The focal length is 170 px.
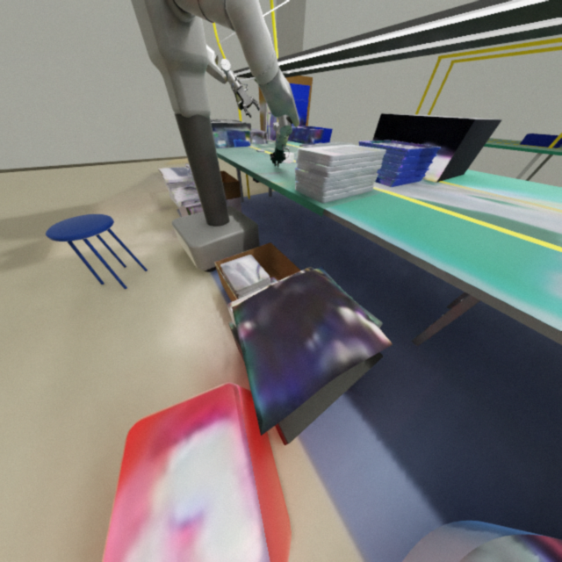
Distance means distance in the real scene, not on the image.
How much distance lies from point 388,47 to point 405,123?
317mm

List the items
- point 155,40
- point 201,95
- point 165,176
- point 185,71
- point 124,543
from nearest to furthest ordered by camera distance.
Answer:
point 124,543 < point 155,40 < point 185,71 < point 201,95 < point 165,176

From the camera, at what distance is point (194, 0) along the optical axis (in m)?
0.51

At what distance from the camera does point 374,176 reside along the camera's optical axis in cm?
71.5

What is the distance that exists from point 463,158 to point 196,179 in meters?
1.49

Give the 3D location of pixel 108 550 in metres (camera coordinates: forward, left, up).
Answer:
(0.293, 0.297, -0.463)

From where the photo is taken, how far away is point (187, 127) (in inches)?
33.87

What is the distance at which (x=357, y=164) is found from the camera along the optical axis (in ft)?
2.07

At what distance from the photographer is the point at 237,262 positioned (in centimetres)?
101.5

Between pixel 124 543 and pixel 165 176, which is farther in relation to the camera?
pixel 165 176

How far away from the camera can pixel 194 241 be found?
1.09 meters

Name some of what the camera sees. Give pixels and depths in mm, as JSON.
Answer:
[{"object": "stool", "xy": [74, 231], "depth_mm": 881}, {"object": "black slanted box", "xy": [451, 137], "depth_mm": 805}]

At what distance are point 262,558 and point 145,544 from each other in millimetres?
206

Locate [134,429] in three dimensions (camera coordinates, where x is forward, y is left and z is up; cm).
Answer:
(40.4, 34.7, -35.3)

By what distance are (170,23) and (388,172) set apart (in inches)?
40.49

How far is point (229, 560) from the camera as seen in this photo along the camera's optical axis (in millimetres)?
288

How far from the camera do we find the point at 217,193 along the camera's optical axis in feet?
3.62

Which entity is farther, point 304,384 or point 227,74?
point 227,74
